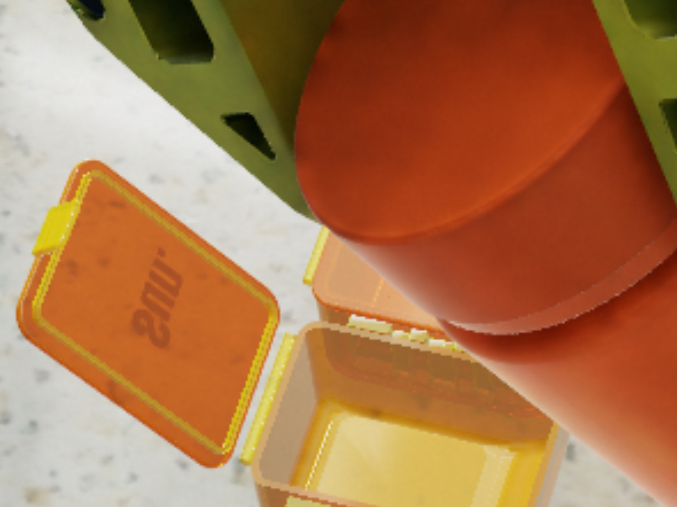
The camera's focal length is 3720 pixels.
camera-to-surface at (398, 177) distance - 0.37 meters
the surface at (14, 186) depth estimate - 0.55 meters
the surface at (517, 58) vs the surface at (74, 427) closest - the surface at (517, 58)
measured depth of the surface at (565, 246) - 0.36 meters
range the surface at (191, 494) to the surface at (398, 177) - 0.16 meters
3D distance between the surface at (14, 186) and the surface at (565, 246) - 0.20 meters
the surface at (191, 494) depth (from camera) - 0.52 meters
